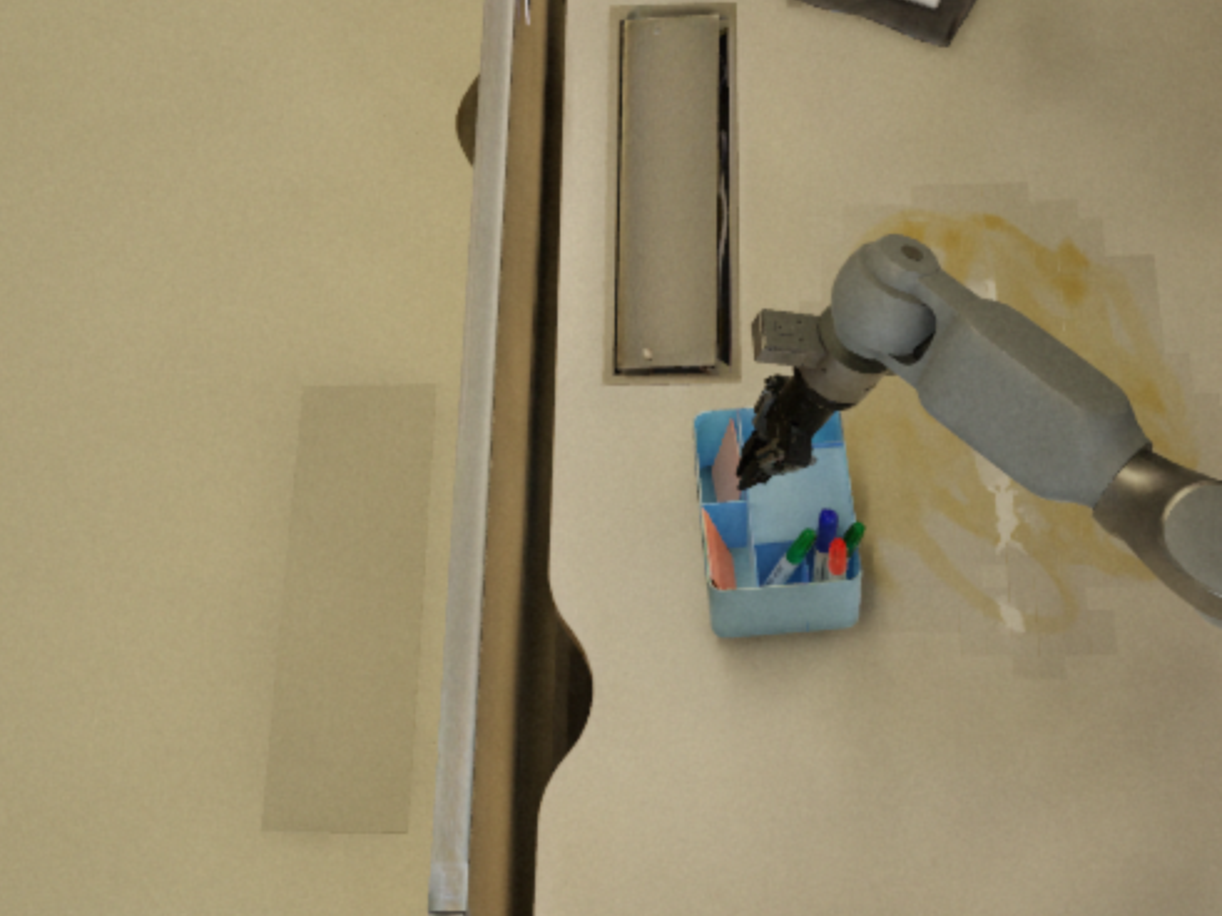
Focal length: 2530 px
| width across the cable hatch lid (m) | 0.10 |
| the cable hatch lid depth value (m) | 2.61 |
